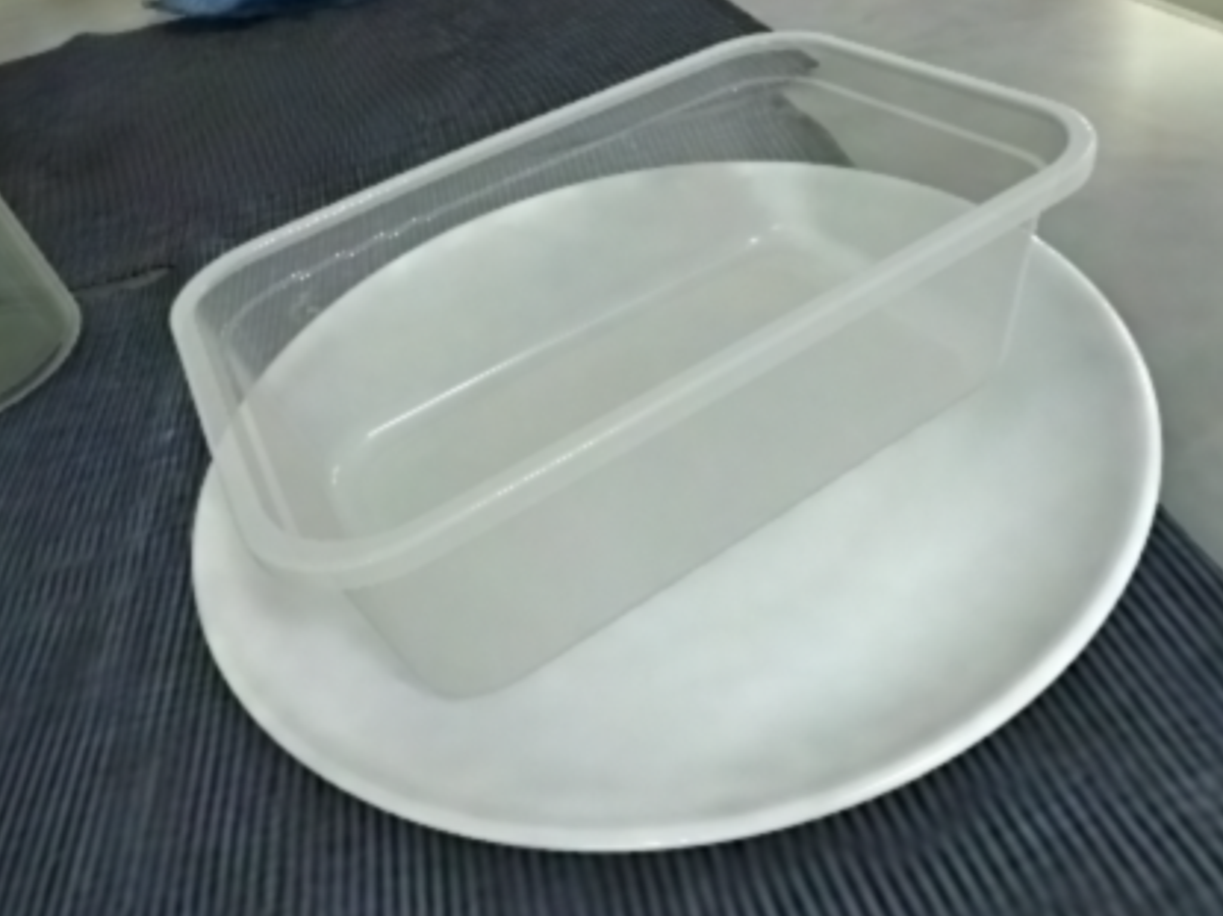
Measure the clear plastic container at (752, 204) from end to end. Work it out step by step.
True size ≈ 14.4 cm
Edge pixels: (236, 527), (1095, 145)
Size in the image = √((1095 − 236)² + (527 − 145)²) = 940 px
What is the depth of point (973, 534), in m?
0.164
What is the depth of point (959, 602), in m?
0.152
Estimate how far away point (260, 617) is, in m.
0.167
